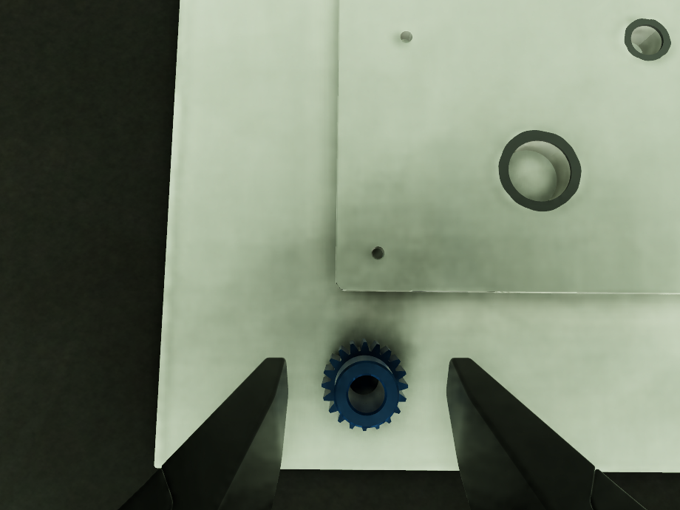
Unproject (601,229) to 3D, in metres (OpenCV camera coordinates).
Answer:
(0.070, -0.007, 0.120)

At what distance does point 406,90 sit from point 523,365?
8.3 cm

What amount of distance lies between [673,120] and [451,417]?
0.337 ft

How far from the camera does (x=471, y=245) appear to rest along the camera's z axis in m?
0.12

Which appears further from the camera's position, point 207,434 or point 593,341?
point 593,341

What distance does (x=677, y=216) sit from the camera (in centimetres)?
12.0

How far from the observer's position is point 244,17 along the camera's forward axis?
0.14 metres

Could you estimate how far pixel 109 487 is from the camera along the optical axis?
130 mm

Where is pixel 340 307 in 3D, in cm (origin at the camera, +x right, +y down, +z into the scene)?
(0.0, 1.5, 12.8)

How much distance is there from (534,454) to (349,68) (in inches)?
4.08

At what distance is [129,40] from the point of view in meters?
0.14

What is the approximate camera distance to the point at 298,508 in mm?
129

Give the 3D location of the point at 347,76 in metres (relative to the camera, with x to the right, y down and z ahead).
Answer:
(0.002, -0.050, 0.125)

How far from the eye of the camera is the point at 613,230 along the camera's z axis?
0.12m

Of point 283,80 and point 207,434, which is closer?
point 207,434

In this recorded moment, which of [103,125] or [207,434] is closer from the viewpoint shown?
[207,434]

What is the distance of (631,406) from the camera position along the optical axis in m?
0.12

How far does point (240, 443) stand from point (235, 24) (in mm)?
120

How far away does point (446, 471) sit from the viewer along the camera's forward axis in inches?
5.09

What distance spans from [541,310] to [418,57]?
0.259ft
